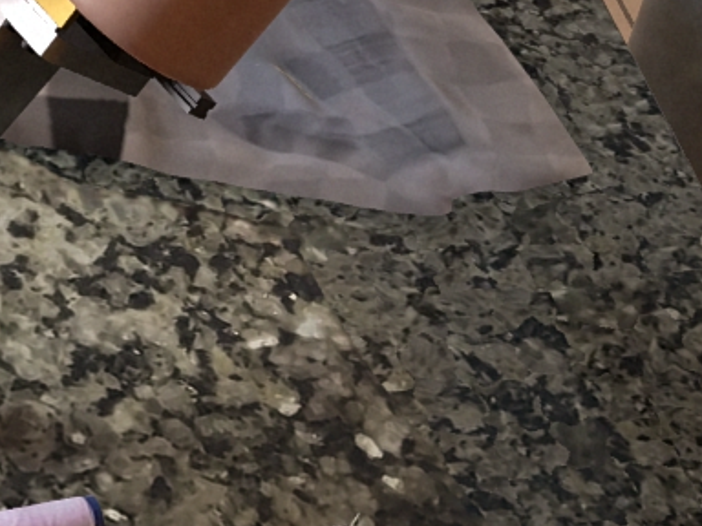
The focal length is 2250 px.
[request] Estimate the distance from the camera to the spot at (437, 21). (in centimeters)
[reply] 78.6 centimeters
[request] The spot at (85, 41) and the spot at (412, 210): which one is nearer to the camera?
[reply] the spot at (85, 41)
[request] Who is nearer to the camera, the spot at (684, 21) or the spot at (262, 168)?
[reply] the spot at (262, 168)
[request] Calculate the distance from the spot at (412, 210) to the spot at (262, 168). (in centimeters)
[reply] 4.9 centimeters
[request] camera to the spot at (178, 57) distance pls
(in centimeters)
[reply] 50.0 centimeters
